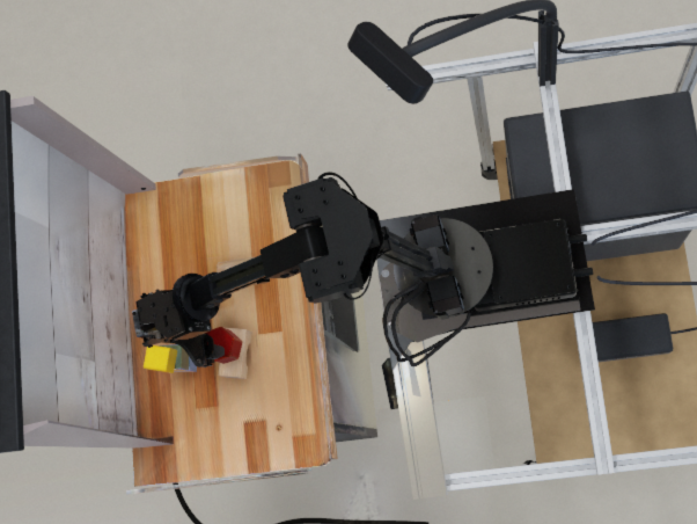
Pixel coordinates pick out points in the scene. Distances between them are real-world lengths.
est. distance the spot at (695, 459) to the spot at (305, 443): 0.47 meters.
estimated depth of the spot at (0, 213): 1.05 meters.
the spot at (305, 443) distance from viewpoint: 1.32 meters.
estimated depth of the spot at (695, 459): 1.23 meters.
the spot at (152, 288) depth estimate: 1.39 meters.
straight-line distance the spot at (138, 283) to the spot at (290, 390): 0.25 meters.
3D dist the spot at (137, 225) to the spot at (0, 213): 0.37 meters.
